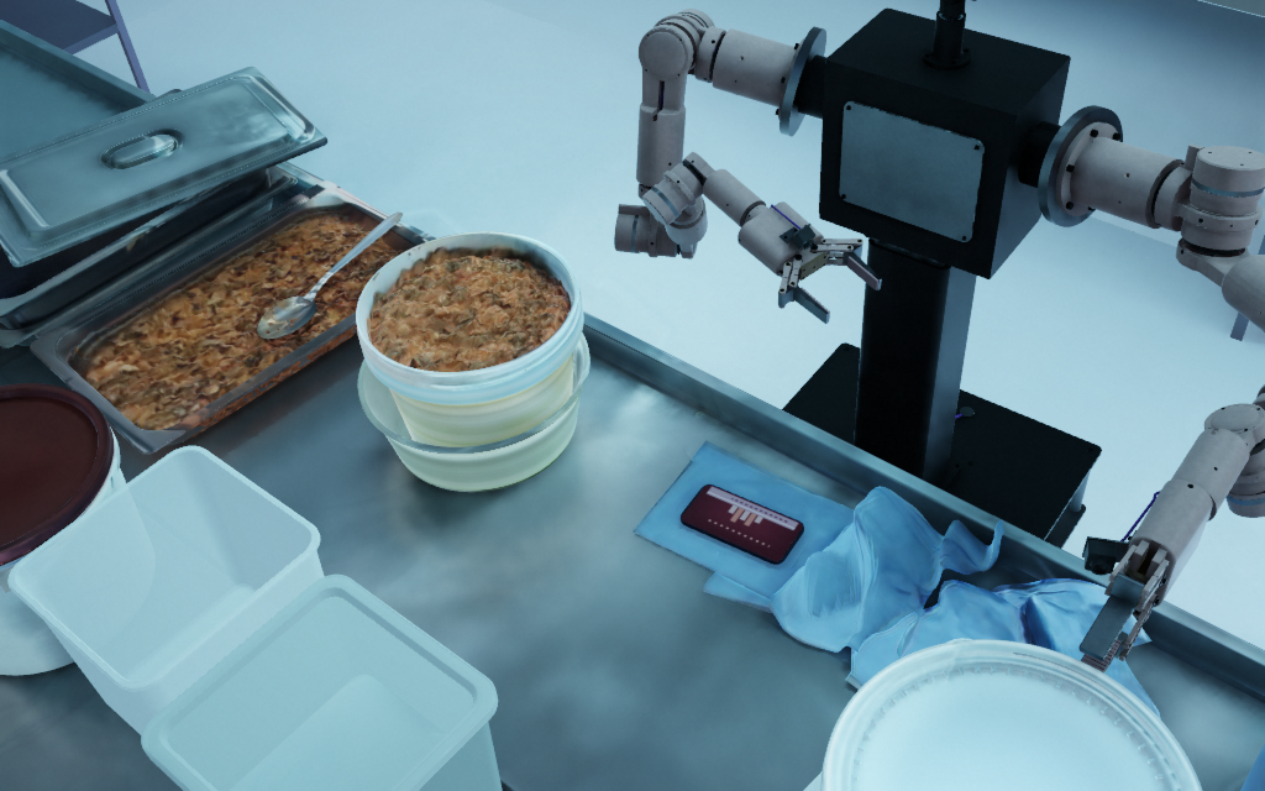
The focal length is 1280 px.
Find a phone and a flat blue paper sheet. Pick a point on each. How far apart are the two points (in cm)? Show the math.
Phone: at (740, 523), depth ≈ 159.0 cm
Flat blue paper sheet: at (728, 472), depth ≈ 166.2 cm
Offset in the image plane ≈ 5.9 cm
Depth offset = 166.2 - 159.0 = 7.2 cm
Straight-line distance = sqrt(offset in the image plane^2 + depth offset^2) = sqrt(5.9^2 + 7.2^2) = 9.3 cm
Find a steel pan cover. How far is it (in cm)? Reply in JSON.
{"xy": [52, 179], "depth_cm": 202.4}
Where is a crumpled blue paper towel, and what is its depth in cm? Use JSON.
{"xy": [829, 587], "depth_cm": 149.4}
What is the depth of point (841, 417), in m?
2.545
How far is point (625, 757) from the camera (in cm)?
137.9
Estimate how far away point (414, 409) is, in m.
1.606
